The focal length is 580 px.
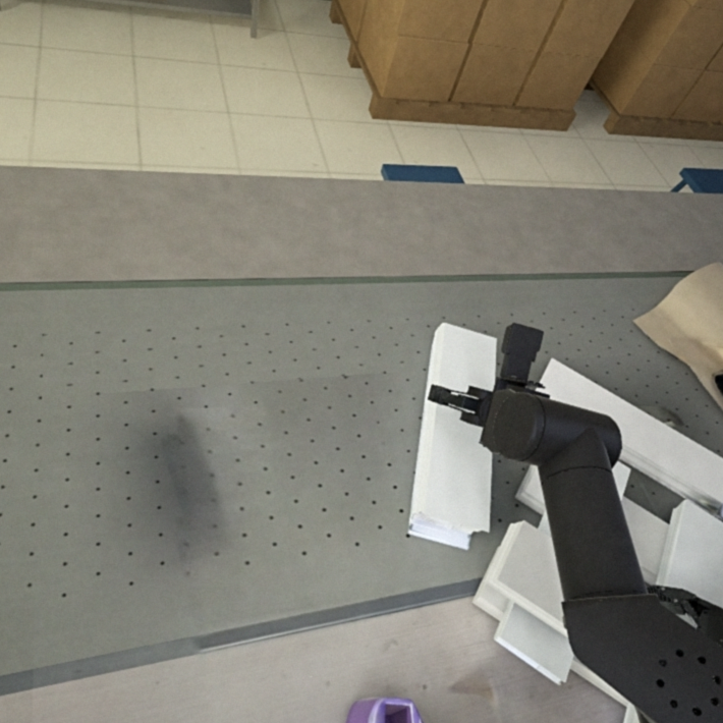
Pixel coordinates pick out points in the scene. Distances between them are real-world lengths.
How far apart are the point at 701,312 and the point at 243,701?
1.202 metres

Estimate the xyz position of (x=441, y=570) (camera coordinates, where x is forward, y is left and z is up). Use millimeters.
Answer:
(878, -121, -317)

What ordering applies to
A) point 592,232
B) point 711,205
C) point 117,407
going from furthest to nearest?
point 711,205 > point 592,232 > point 117,407

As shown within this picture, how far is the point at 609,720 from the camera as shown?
2.660 ft

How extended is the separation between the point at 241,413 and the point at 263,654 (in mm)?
362

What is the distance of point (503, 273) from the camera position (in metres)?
1.307

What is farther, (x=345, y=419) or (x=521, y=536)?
(x=345, y=419)

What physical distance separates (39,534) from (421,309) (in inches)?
30.06

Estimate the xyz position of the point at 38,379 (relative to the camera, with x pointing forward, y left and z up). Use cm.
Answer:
(90.6, 50.2, -2.8)

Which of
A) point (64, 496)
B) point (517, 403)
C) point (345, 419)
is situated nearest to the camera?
point (517, 403)

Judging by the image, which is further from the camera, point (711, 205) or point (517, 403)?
point (711, 205)

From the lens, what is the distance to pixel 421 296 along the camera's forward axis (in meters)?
1.203

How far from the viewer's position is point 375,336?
1.113 m

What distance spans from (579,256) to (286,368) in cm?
80.7

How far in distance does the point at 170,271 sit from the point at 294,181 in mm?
389

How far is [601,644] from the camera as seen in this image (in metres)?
0.465

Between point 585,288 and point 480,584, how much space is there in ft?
2.494

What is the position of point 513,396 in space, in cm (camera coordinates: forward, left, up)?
(63.2, -16.6, -3.8)

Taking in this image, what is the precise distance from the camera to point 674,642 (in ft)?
1.474

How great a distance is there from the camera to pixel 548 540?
0.825 m

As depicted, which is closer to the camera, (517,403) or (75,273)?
(517,403)

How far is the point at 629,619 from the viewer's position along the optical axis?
1.533 feet

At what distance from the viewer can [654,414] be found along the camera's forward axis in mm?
1164
